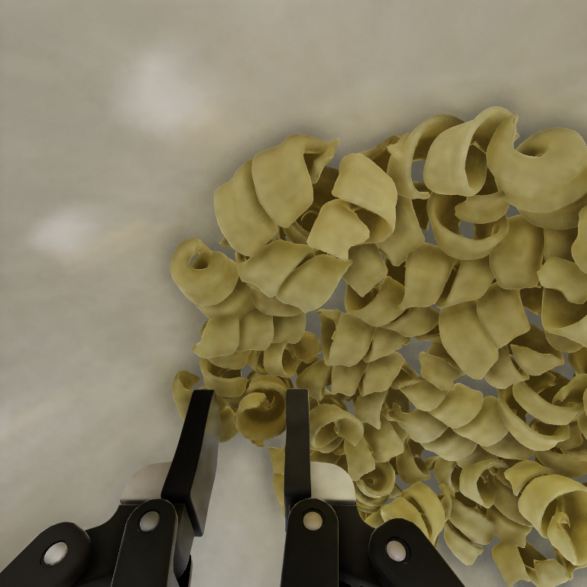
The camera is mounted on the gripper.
### Does the surface at (386, 302) sit beyond the 6 centimeters mark from the camera?
yes

### What's the camera's distance to the surface at (206, 438), in centimetres? Leave out the unit.
11.3

### So how far away from us is the surface at (505, 144) in this picture, in centimetres? Leave out the unit.
7.1

